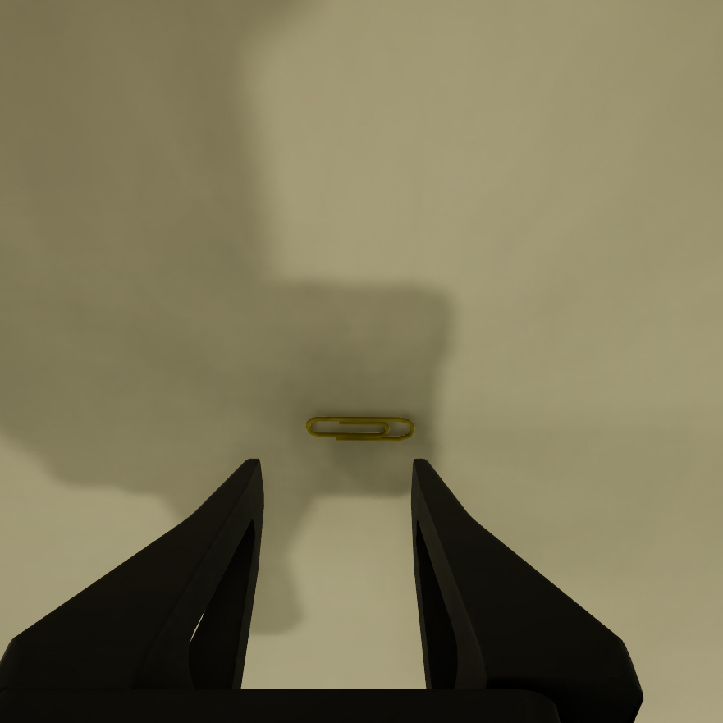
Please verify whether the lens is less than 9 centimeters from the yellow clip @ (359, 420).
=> Nope.
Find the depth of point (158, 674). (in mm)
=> Somewhere near 87 millimeters.
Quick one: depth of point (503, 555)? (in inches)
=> The depth is 4.2 inches.
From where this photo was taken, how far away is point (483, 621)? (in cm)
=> 8.9 centimeters from the camera.
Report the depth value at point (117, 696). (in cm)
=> It's 7.8 centimeters away.
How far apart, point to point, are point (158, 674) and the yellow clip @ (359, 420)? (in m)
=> Approximately 0.095 meters.
